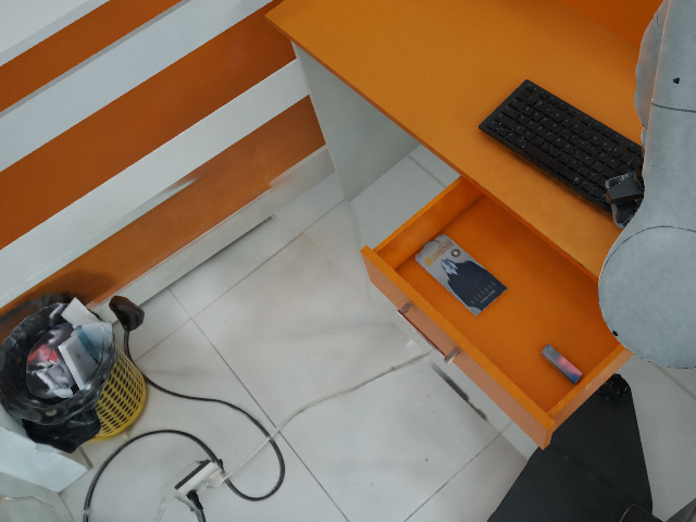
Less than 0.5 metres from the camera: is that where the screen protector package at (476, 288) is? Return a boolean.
False
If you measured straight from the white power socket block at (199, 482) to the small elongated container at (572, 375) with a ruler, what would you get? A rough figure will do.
Roughly 1.0 metres.
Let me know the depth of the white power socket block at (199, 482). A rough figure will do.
Roughly 1.7 metres.
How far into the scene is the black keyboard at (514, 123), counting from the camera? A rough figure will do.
Roughly 1.2 metres.
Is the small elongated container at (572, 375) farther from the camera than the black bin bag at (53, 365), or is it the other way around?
The black bin bag.
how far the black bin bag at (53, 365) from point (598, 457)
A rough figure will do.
Roughly 1.3 metres.
